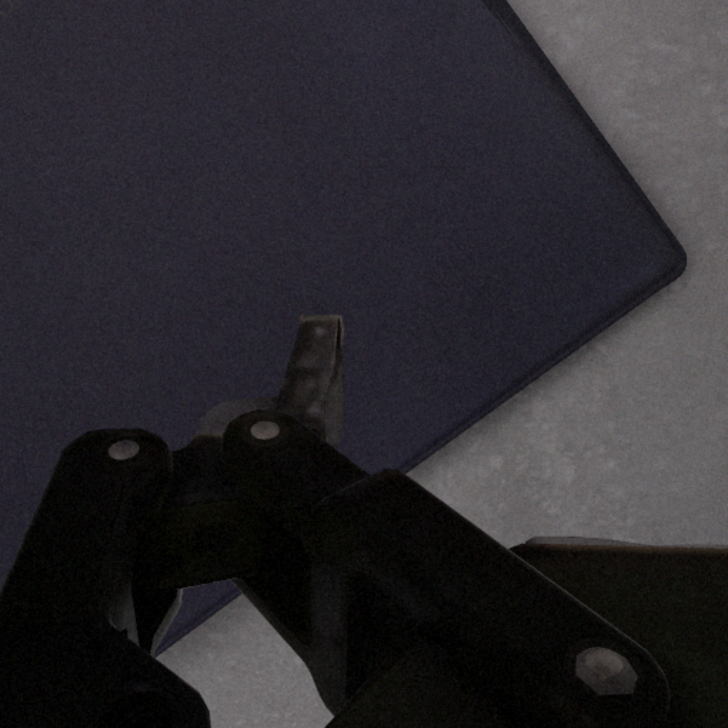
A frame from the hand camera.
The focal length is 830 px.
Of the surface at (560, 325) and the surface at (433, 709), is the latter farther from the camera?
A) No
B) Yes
A)
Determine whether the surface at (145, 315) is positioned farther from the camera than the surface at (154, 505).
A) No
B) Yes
B)
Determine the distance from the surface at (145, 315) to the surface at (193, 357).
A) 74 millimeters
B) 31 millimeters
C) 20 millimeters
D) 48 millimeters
C)
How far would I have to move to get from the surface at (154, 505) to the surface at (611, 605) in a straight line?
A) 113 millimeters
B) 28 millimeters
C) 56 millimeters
C)
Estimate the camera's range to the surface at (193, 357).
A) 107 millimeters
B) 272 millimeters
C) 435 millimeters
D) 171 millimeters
B)
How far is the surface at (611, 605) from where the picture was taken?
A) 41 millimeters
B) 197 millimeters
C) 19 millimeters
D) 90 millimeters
D)
